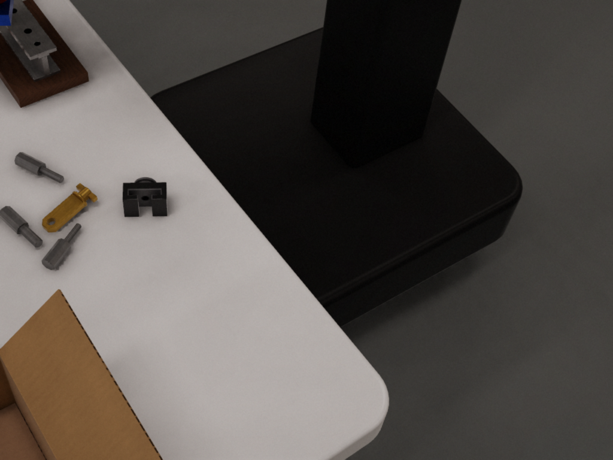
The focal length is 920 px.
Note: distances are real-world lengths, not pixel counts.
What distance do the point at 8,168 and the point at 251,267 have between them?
284 mm

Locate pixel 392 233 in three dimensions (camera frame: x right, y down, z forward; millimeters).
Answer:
(155, 7, 1652)

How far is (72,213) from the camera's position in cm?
93.7

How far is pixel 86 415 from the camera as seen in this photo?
68.8 centimetres

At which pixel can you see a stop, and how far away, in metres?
(136, 196), 0.933 metres

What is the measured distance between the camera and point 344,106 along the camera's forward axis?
5.420ft

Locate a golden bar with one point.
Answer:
(69, 211)

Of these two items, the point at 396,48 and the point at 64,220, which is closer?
the point at 64,220

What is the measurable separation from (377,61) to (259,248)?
66.0 cm

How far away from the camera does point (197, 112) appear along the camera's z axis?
1782 mm

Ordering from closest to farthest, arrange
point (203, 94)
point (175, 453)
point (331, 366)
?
point (175, 453)
point (331, 366)
point (203, 94)

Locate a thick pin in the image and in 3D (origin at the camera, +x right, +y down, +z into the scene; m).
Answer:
(11, 214), at (-0.297, -0.015, 0.925)

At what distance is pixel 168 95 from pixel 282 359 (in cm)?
103.4

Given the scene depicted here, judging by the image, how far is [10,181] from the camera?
968 millimetres

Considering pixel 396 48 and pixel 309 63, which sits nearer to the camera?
pixel 396 48

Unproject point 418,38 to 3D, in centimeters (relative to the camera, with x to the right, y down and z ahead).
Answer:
(18.7, -31.9, 153.2)

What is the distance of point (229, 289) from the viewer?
915mm

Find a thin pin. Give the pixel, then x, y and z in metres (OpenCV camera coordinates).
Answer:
[55, 257], at (-0.247, 0.027, 0.902)

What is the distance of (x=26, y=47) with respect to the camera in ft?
3.306

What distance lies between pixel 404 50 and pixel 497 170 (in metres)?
0.359

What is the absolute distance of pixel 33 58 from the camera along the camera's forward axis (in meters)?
1.006
